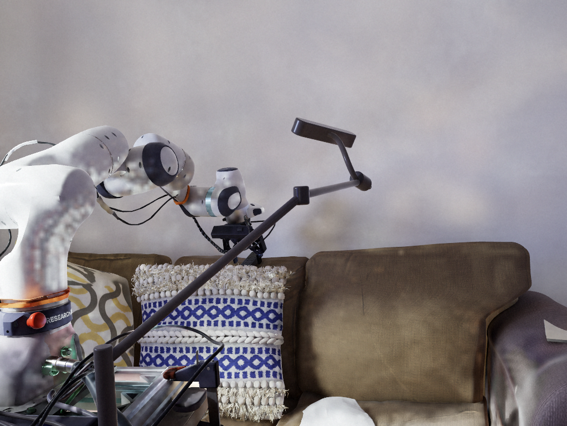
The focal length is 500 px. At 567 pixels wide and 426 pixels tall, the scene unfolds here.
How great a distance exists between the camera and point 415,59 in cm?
179.5

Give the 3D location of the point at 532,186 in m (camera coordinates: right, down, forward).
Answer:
(0.863, -0.093, 1.728)

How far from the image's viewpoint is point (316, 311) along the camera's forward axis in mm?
1556

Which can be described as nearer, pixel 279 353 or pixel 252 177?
pixel 279 353

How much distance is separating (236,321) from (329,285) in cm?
33.1

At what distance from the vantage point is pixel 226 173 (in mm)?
1557

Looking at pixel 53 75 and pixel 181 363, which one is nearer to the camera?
pixel 181 363

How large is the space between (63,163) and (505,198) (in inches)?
56.76

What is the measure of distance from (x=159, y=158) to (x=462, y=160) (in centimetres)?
112.8

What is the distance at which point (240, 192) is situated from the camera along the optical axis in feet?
5.213

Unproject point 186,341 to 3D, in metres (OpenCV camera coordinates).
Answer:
(-0.282, 0.374, 1.448)

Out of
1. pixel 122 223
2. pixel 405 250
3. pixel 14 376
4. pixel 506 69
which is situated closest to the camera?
pixel 14 376

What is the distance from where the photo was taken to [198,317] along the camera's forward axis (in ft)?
4.784

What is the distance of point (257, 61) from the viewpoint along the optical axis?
193.8cm

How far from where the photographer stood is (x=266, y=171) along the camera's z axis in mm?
1958

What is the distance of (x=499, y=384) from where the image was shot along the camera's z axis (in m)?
1.321

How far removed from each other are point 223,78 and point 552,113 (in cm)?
120.1

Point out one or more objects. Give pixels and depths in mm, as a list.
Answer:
- brown furniture (347, 325): 1505 mm
- whitish flat panel (559, 333): 1257 mm
